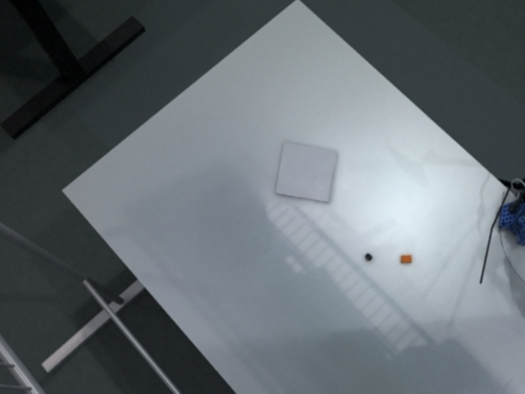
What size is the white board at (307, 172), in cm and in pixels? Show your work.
True span ≈ 13.5 cm
Edge pixels: (279, 168), (333, 177)
Apparent span = sqrt((333 - 279)^2 + (177 - 168)^2) = 55 px
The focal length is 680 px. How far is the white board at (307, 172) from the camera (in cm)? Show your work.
Distance = focal length * true span / apparent span = 680 * 13.5 / 55 = 166.9 cm
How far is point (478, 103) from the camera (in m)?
2.55
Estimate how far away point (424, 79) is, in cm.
258.5
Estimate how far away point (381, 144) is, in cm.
170.3
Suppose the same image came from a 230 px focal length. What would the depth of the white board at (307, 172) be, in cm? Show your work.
Distance = focal length * true span / apparent span = 230 * 13.5 / 55 = 56.5 cm
